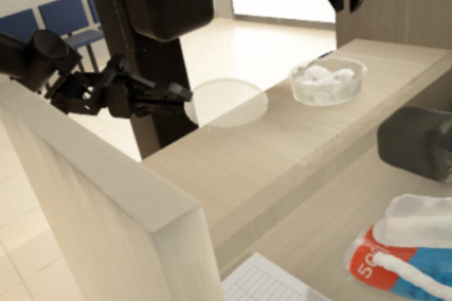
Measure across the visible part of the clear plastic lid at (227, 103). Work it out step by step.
Actual size ~ 15.7 cm
Edges: (184, 103), (267, 103)
Apparent size = 267 - 184 = 83 px
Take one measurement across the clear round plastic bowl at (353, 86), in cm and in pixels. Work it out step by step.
Actual size ~ 13.8 cm
Edges: (290, 82), (362, 82)
Apparent size = 362 - 290 = 72 px
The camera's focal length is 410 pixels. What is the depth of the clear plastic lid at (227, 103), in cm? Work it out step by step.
Depth = focal length * actual size / apparent size = 410 * 15.7 / 83 = 77.6 cm
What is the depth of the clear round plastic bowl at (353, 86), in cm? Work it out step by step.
Depth = focal length * actual size / apparent size = 410 * 13.8 / 72 = 78.6 cm
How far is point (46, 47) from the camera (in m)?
0.790
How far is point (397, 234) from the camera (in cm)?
77.5
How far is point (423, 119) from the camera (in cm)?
98.8
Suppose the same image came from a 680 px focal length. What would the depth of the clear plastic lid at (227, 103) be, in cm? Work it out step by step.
Depth = focal length * actual size / apparent size = 680 * 15.7 / 83 = 128.6 cm
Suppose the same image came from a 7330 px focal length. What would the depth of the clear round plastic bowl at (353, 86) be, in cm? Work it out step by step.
Depth = focal length * actual size / apparent size = 7330 * 13.8 / 72 = 1404.9 cm
